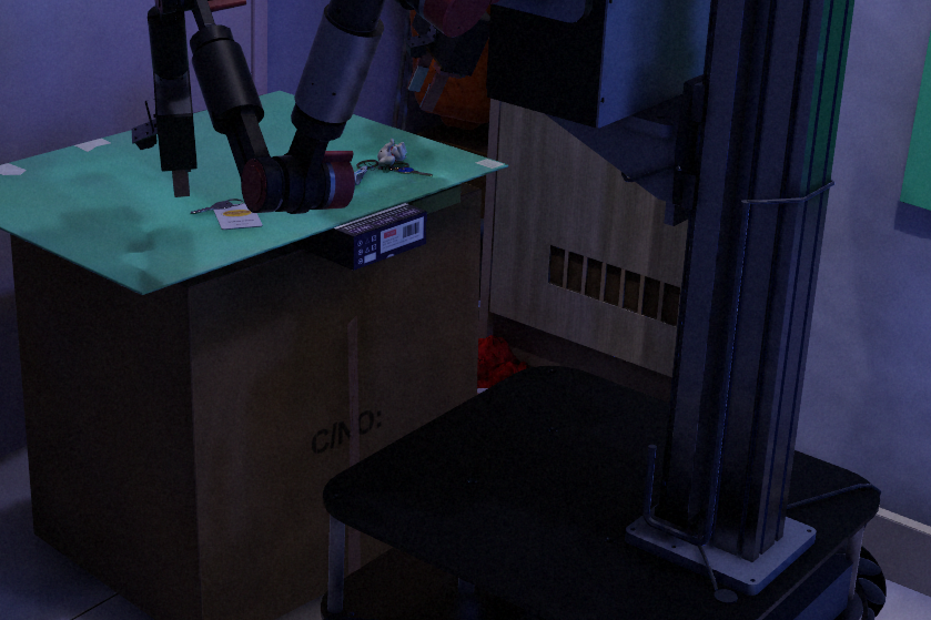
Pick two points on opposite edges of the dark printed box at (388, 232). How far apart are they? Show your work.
True size ~ 15.5 cm
Edges: (320, 257), (427, 219)
Apparent size = sqrt((427 - 320)**2 + (257 - 219)**2) = 114 px
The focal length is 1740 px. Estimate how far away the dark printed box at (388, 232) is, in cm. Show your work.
Distance = focal length * true size / apparent size = 1740 * 15.5 / 114 = 236.6 cm
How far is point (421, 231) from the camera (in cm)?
237.6
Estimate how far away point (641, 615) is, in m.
2.052
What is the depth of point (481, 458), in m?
2.371
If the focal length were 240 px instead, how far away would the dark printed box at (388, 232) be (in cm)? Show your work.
Distance = focal length * true size / apparent size = 240 * 15.5 / 114 = 32.6 cm
